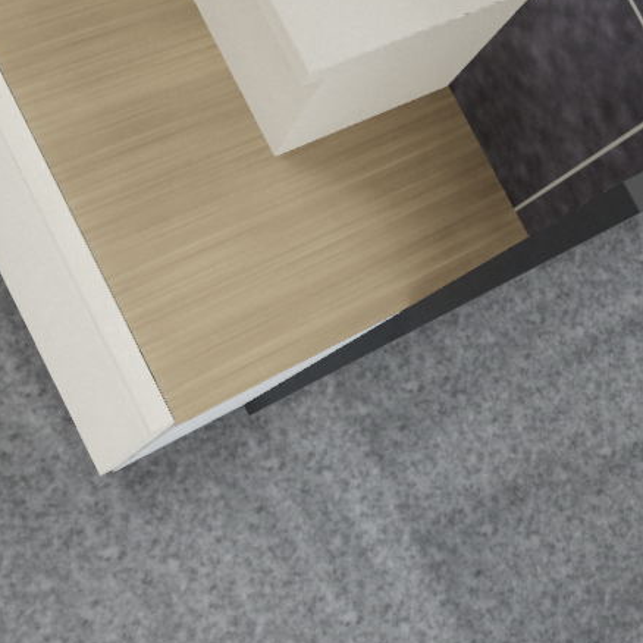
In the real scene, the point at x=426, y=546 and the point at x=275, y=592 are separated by 15.2cm, point to point.
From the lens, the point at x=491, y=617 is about 101.3cm away.
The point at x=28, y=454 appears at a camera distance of 93.8cm.
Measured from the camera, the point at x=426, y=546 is 100.9cm away.
